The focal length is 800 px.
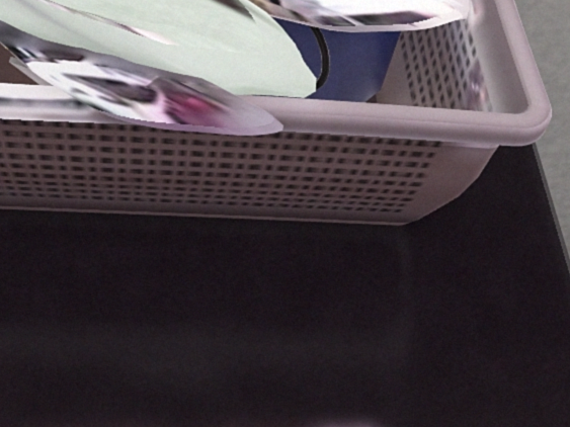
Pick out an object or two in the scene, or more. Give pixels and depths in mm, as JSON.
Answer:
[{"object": "black cord", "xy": [324, 68], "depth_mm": 327}]

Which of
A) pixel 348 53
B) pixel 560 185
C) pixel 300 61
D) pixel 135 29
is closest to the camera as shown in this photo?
pixel 135 29

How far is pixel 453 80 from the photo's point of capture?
36.6 centimetres

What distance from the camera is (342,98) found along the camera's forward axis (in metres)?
0.40

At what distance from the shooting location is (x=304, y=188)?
334 mm

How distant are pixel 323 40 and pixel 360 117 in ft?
0.20

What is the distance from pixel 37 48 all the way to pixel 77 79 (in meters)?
0.02

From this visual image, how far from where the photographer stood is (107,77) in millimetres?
269

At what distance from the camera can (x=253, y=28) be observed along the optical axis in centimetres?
29.7

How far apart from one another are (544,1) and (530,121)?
0.70 metres

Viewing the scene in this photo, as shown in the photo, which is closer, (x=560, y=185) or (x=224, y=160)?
(x=224, y=160)

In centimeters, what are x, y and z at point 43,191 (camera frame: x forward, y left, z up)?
(33.3, 10.0, 0.9)

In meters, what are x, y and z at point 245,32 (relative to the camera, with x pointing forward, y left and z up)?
(0.294, 0.014, 0.066)

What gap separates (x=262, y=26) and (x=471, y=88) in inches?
3.96

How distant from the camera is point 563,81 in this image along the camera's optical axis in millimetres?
1037

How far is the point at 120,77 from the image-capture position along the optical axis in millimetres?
269

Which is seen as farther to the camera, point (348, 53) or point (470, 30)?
point (348, 53)

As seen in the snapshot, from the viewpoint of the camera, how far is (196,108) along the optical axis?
266 millimetres
